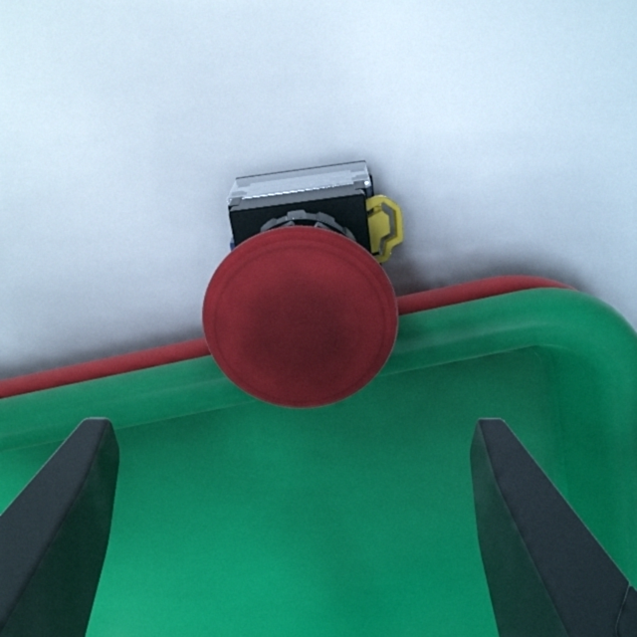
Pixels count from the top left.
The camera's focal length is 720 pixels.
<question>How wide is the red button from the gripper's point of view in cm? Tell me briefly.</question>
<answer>The red button: about 3.4 centimeters.</answer>
